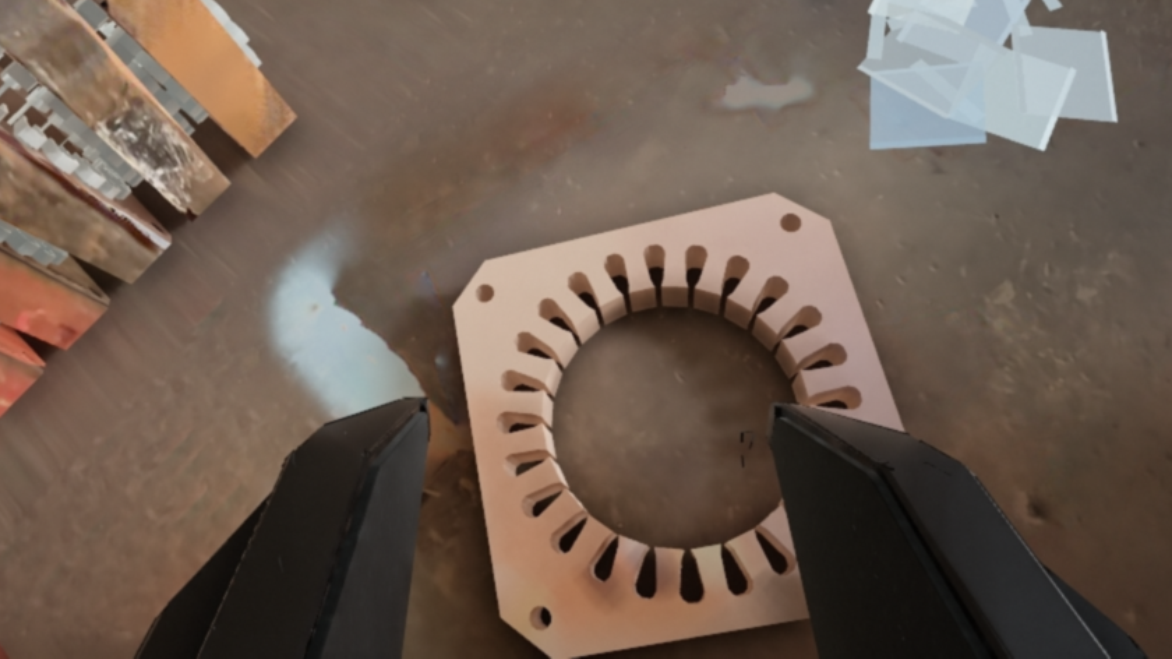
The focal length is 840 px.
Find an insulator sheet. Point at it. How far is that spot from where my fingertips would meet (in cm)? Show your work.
Where the fingertips would meet: pixel (596, 416), depth ≈ 10.5 cm
Insulator sheet: pixel (1082, 71), depth ≈ 29.4 cm
Ahead = object depth - fingertip depth = 29.4 - 10.5 = 18.9 cm
Right of the fingertips ≈ 19.3 cm
Down from the fingertips ≈ -8.4 cm
Total distance = sqrt(ahead^2 + right^2 + down^2) = sqrt(18.9^2 + 19.3^2 + (-8.4)^2) = 28.3 cm
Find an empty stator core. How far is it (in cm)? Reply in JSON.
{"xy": [537, 573], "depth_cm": 25.6}
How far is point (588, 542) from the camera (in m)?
0.256
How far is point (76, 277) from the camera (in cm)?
33.6
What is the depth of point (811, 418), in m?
0.092
